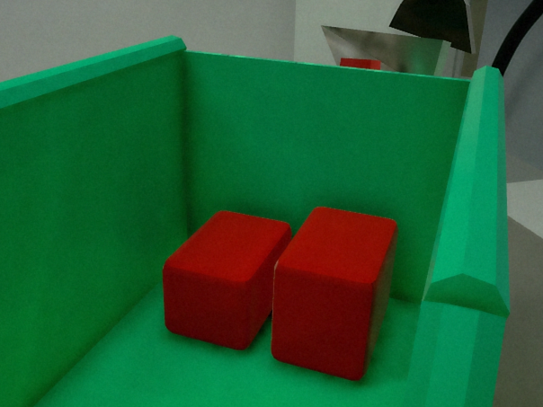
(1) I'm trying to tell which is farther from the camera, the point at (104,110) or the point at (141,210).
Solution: the point at (141,210)
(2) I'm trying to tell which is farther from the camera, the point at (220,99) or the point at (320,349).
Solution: the point at (220,99)
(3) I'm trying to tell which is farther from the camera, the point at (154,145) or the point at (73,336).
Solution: the point at (154,145)
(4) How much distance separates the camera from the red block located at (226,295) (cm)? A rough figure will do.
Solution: approx. 16 cm
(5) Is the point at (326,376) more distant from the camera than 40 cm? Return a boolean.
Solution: false
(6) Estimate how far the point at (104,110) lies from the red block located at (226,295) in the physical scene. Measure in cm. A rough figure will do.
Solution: approx. 6 cm
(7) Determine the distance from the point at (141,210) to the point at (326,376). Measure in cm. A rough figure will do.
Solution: approx. 8 cm
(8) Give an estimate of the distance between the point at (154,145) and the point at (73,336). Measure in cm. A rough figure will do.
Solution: approx. 6 cm
